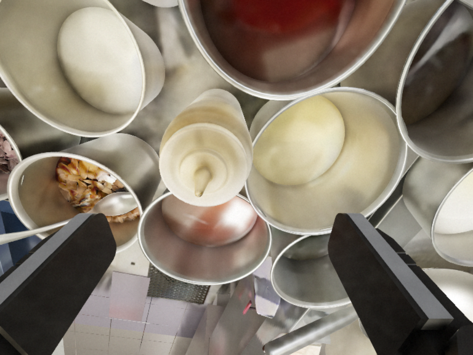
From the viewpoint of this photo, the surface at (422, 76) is 25.1cm away.
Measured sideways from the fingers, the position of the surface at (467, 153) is 23.7cm right.
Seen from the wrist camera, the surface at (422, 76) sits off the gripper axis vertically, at 4.9cm up.
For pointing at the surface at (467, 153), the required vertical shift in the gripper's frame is down.
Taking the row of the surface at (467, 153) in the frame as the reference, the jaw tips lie below it.
